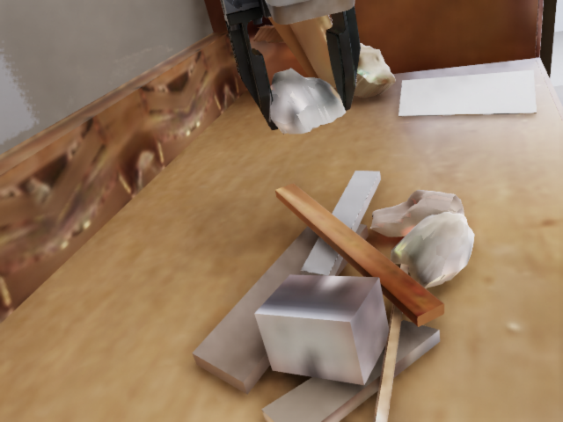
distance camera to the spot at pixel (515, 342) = 23 cm.
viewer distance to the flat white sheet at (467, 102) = 49 cm.
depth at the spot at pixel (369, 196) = 35 cm.
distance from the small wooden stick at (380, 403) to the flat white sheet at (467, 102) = 38 cm.
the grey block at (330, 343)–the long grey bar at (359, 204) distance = 14 cm.
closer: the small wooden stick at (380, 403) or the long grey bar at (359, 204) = The small wooden stick.
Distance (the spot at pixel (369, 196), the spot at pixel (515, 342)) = 15 cm.
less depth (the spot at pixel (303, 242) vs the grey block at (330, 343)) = The grey block at (330, 343).
